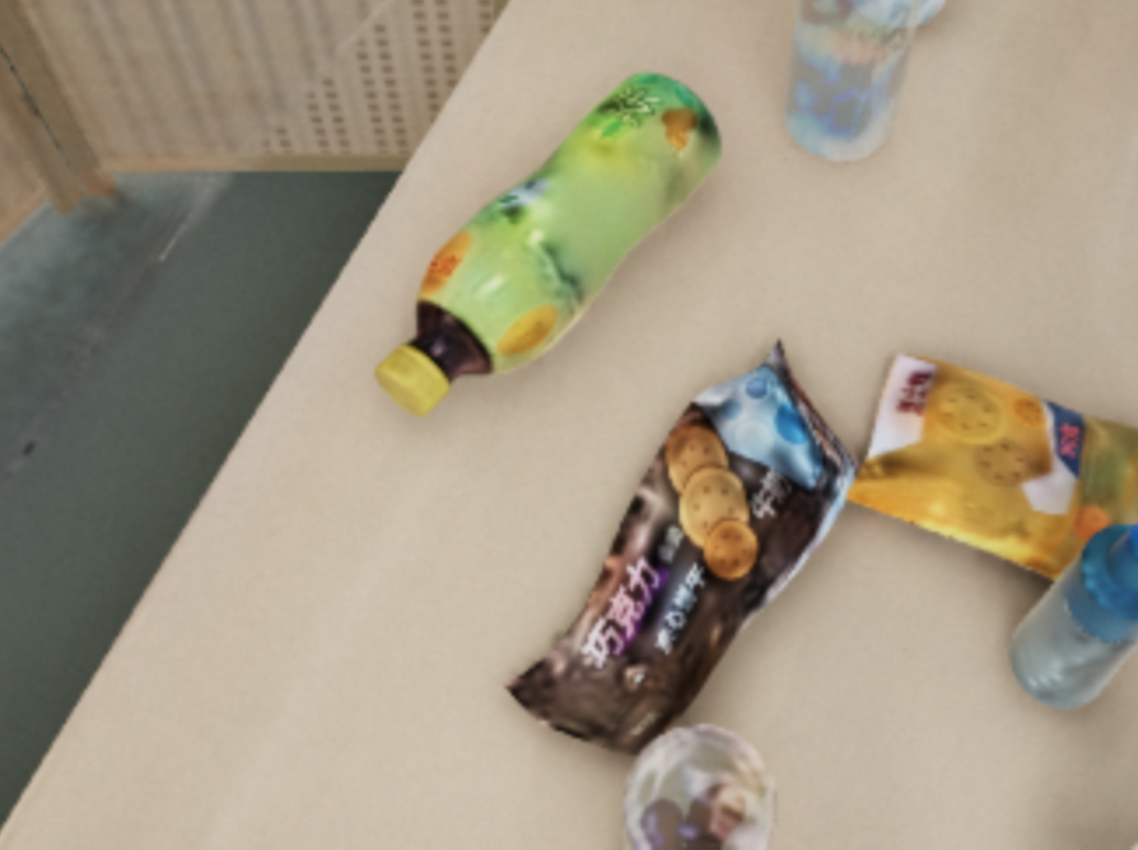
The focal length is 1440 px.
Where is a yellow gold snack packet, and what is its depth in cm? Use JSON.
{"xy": [929, 452], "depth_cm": 65.7}
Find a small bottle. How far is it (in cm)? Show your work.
Location: (1048, 638)
Edge pixels: (1029, 612), (1109, 678)
Apparent span = √((1109 - 1029)² + (678 - 612)²) = 104 px
True span ≈ 4.0 cm
Distance from the camera = focal length · true span / apparent span = 1440 · 4.0 / 104 = 55.4 cm
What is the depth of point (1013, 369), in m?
0.71
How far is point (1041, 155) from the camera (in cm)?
78.1
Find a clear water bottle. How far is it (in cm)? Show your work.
Location: (852, 54)
Edge pixels: (795, 17), (913, 39)
Apparent span = √((913 - 795)² + (39 - 17)²) = 120 px
True span ≈ 5.8 cm
Distance from the camera = focal length · true span / apparent span = 1440 · 5.8 / 120 = 69.6 cm
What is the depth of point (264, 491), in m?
0.66
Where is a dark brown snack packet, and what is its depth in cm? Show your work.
Location: (660, 613)
Edge pixels: (578, 737), (806, 395)
Apparent span = √((806 - 578)² + (737 - 395)²) = 411 px
True span ≈ 18.7 cm
Distance from the camera = focal length · true span / apparent span = 1440 · 18.7 / 411 = 65.5 cm
